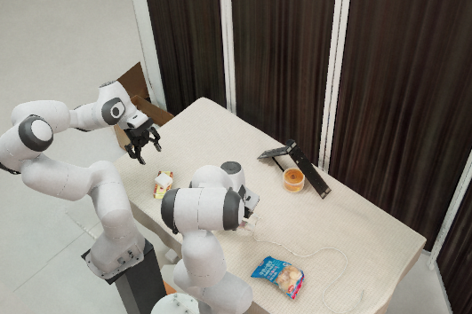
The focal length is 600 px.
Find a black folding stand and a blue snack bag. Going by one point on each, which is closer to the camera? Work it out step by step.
Black folding stand: at (297, 156), depth ≈ 237.2 cm
Blue snack bag: at (287, 274), depth ≈ 214.4 cm
Compare the depths: 214.4 < 237.2
Closer: blue snack bag
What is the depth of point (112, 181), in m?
1.970
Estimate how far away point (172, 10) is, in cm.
276.3
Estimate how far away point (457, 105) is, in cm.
226.1
